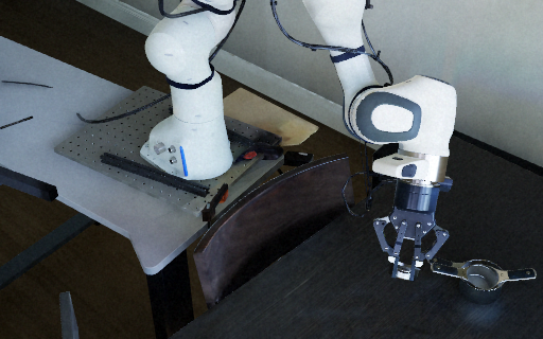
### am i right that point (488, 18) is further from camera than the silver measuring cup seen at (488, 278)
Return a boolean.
true

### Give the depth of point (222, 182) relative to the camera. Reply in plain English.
Depth: 1.79 meters.

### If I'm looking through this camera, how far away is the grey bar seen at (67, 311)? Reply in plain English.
The grey bar seen at (67, 311) sits about 1.56 meters away.

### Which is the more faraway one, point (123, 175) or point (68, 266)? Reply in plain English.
The more distant is point (68, 266).

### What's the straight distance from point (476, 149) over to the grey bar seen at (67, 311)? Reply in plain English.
Around 1.05 meters.

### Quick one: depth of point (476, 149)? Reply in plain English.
The depth is 1.98 meters.

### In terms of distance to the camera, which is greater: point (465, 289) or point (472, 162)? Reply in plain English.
Point (472, 162) lies farther out.

